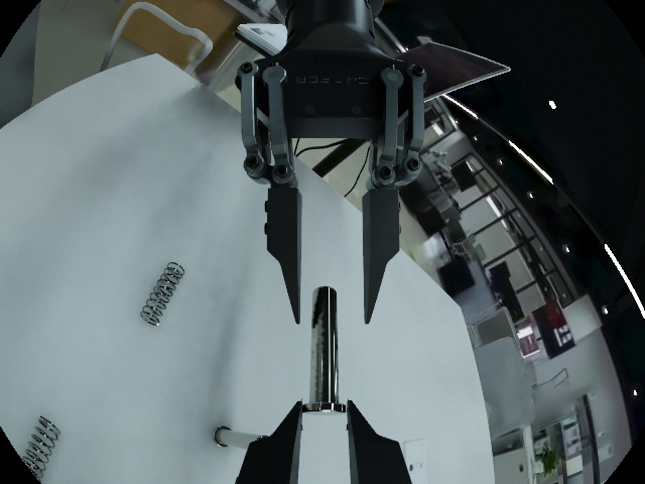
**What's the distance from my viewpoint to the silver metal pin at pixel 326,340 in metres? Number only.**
0.100

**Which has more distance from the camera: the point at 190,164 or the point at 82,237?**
point at 190,164

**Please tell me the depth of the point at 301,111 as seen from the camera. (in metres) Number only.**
0.100

